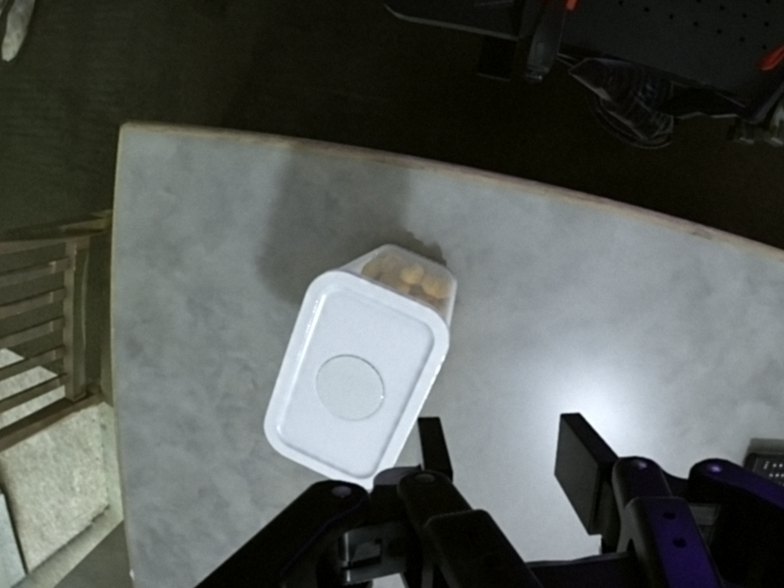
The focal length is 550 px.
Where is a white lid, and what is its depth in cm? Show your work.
Pixel: (402, 341)
Opposite edges: (286, 350), (421, 408)
Size in the image = sqrt((421 - 286)**2 + (408 - 350)**2) = 147 px
Real size ~ 10.5 cm
Distance from the camera = focal length * real size / size in the image = 550 * 10.5 / 147 = 39.3 cm
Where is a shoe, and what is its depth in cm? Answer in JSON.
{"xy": [18, 30], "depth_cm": 131.1}
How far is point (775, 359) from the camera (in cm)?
46.0
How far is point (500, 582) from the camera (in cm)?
7.3
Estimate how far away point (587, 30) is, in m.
0.422
